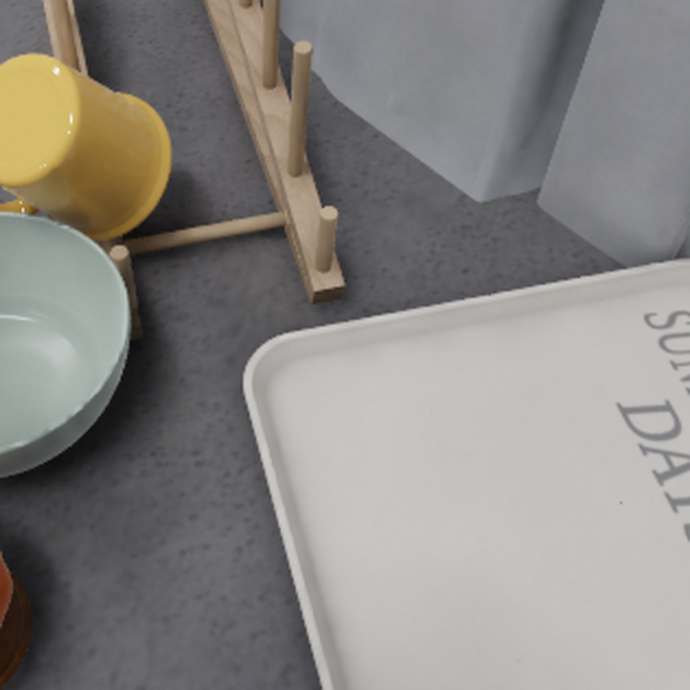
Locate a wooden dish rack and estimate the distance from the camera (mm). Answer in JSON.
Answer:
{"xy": [309, 239], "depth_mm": 495}

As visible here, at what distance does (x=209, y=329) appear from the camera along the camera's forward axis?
1.588ft

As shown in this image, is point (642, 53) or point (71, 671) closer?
point (71, 671)

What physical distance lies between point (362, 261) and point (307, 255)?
3.9cm

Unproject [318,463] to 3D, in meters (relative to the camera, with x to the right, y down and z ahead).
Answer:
(-0.013, 0.054, 0.437)

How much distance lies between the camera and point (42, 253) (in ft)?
1.51

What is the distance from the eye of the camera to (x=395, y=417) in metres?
0.45

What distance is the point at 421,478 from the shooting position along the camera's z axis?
43.6cm

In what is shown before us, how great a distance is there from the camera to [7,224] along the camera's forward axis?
1.475 ft

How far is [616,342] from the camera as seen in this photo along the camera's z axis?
489mm

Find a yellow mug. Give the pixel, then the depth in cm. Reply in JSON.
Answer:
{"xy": [82, 174], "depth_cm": 41.9}

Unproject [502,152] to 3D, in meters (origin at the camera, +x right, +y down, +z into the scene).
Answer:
(0.085, -0.105, 0.534)

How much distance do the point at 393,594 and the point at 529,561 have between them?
6.0 cm

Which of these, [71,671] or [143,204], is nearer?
[71,671]

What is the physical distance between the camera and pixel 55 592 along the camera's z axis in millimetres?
397

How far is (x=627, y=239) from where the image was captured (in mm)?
513

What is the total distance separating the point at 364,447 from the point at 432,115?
0.695 feet

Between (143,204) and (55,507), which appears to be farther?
(143,204)

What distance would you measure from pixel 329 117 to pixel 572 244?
0.16 meters
